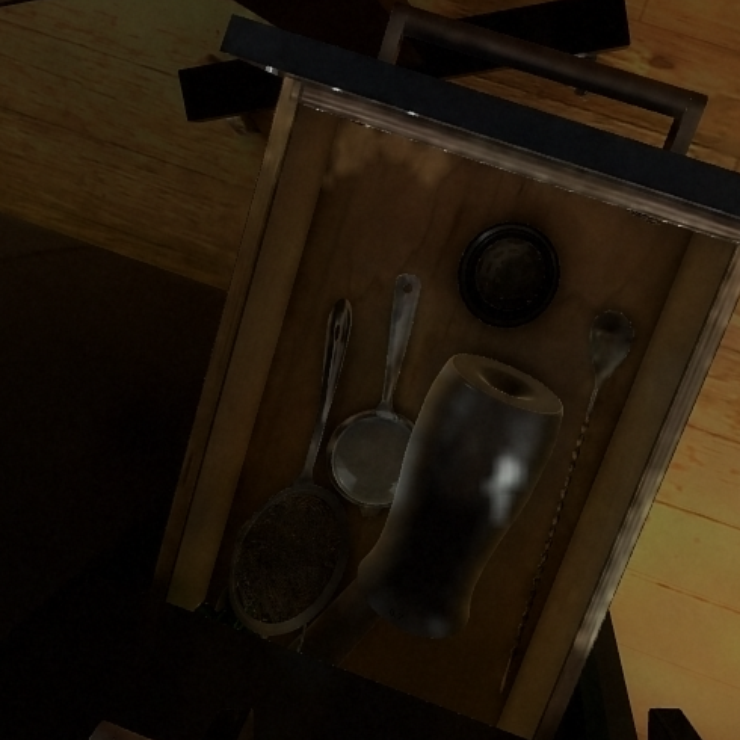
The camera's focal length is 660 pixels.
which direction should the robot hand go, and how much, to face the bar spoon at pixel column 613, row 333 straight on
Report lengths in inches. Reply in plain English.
The offset is 4.6 in to the right and 4.0 in up.
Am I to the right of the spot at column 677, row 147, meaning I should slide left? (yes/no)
No.
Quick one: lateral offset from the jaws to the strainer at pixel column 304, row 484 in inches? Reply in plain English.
Just about 3.6 in to the left.
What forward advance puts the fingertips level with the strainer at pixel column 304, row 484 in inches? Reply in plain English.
11.9 in along the approach axis.
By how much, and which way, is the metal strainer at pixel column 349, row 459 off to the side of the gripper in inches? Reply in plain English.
Close to 2.3 in to the left.
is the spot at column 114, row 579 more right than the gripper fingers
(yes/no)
No.
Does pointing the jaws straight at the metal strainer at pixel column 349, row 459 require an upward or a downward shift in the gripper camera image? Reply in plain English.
Needs to go up.
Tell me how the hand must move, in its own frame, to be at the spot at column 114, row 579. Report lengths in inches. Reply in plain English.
Measured from the fingertips in the gripper frame, the spot at column 114, row 579 lies 7.9 in to the left, 2.0 in down and 10.5 in forward.
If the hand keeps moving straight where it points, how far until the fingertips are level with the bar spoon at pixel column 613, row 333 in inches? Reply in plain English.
10.7 in ahead.
